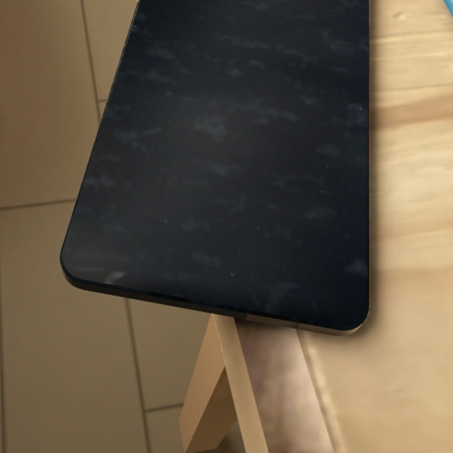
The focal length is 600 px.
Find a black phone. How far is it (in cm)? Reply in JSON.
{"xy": [202, 154], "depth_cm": 16.1}
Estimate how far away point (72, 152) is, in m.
1.158
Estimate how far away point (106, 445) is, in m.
0.888
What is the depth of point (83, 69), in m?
1.271
